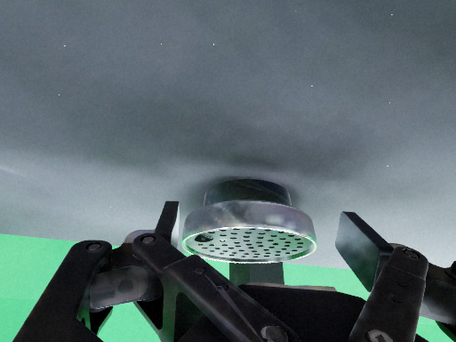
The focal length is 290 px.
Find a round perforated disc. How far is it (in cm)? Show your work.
Location: (287, 233)
Edge pixels: (185, 221), (311, 221)
Size in the image = 311 - 185 = 126 px
True size ≈ 7.8 cm
Distance from the camera = focal length * true size / size in the image = 290 * 7.8 / 126 = 18.0 cm
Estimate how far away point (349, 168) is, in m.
0.173
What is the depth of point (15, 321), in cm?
37.2
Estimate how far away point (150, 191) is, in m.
0.211
